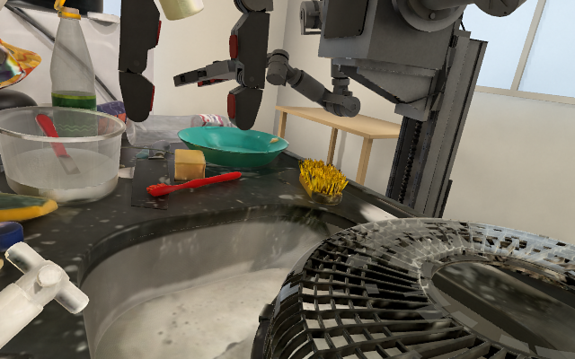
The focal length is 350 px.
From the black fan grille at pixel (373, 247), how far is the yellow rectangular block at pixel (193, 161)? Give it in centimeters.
34.4 cm
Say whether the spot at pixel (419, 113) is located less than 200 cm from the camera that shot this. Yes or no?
Yes
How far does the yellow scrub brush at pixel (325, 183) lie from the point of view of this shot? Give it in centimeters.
53.0 cm
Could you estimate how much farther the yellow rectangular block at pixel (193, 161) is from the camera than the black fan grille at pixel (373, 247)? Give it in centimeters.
25.2 cm
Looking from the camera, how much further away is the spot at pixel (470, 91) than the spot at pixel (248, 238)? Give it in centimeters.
41.5 cm
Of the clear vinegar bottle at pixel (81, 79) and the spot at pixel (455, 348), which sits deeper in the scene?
The clear vinegar bottle at pixel (81, 79)
